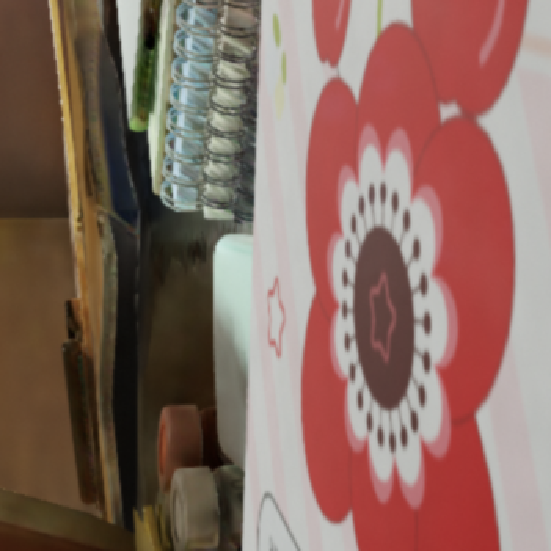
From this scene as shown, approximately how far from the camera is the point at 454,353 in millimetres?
143

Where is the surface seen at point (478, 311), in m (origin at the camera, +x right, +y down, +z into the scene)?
(0.020, 0.004, 0.136)

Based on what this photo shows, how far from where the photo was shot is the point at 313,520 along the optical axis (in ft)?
0.674

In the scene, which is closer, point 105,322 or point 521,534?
point 521,534

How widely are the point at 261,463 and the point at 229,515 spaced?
23.1 cm

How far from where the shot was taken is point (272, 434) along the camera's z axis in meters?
0.233

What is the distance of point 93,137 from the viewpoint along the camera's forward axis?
1.804ft

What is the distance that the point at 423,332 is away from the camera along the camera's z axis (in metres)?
0.153

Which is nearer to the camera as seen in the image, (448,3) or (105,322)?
(448,3)

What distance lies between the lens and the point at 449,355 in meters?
0.144

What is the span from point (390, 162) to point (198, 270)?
0.349 metres

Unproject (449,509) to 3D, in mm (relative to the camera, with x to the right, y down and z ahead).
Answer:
(18, 25, 145)

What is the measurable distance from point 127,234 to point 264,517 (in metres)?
0.291

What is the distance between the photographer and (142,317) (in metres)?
0.543

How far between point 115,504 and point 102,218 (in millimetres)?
135

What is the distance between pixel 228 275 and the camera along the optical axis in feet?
1.504

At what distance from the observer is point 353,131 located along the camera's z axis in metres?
0.179

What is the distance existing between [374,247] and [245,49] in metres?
0.234

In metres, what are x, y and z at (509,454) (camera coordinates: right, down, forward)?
(0.022, 0.017, 0.129)
